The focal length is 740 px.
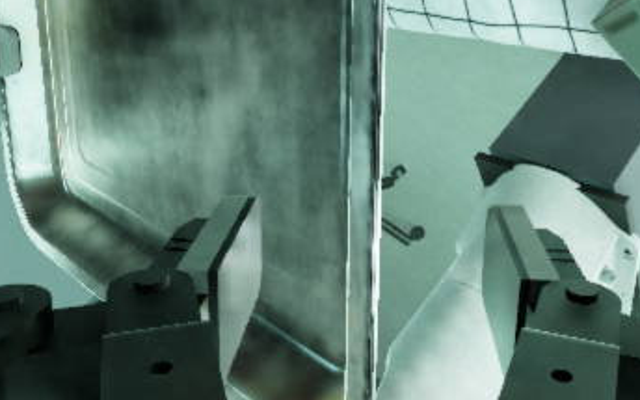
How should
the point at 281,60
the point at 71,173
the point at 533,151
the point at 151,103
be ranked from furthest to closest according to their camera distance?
the point at 533,151 → the point at 71,173 → the point at 151,103 → the point at 281,60

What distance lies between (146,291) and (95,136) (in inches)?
9.29

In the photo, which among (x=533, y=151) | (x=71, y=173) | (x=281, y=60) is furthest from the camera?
(x=533, y=151)

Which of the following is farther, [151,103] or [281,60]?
[151,103]

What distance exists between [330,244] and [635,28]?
331 millimetres

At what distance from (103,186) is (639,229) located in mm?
571

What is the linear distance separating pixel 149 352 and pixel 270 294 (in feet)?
0.535

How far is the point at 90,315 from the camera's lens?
11.8cm

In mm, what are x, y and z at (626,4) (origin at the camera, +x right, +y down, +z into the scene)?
(194, -124, 444)

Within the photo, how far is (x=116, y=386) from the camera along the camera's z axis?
8.3 cm

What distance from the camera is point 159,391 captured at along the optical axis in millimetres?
82

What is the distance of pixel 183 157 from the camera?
10.93 inches

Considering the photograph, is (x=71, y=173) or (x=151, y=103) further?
(x=71, y=173)

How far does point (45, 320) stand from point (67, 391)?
1.0cm

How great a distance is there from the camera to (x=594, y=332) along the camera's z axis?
10.1 cm

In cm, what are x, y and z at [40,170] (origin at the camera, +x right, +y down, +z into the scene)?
(-13.0, -1.5, 37.3)

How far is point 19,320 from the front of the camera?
0.106 metres

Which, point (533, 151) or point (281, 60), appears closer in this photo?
point (281, 60)

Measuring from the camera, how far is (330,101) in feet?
0.672

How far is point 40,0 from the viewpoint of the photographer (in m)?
0.346

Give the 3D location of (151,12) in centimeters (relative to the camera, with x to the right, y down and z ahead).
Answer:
(-6.0, -6.8, 27.2)

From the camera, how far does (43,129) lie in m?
0.367

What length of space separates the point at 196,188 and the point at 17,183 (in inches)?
5.39
